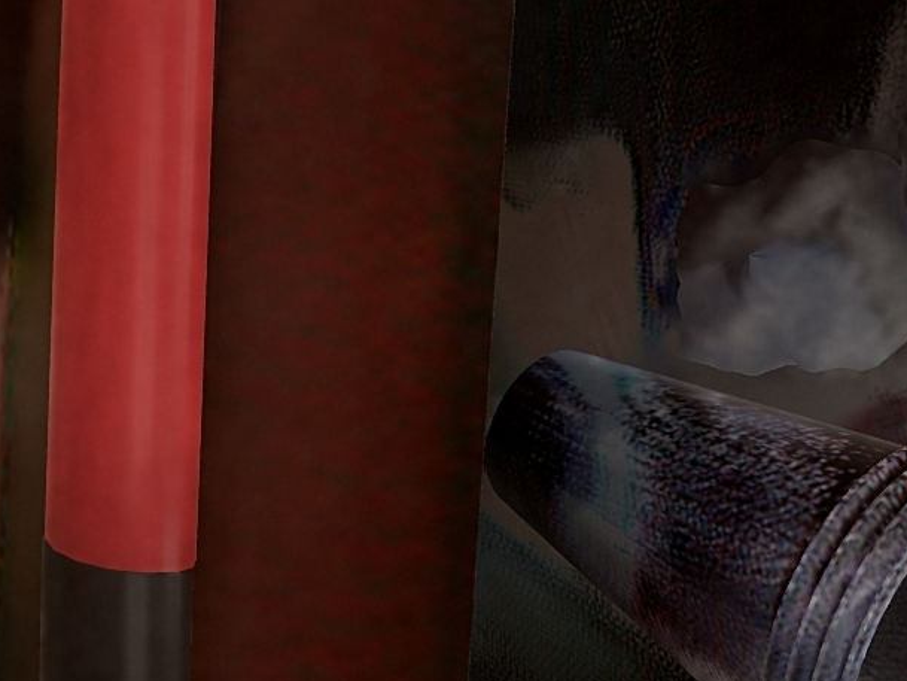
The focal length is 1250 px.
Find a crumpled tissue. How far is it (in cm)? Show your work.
Position in the image: (749, 268)
Opposite edges: (792, 143), (800, 367)
Size in pixels = √((800 − 792)² + (367 − 143)²) = 224 px
Real size ≈ 6.3 cm
Distance from the camera = focal length × real size / size in pixels = 1250 × 6.3 / 224 = 35.2 cm
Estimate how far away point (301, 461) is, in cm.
8.5
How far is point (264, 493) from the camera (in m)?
0.084
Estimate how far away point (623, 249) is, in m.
0.438
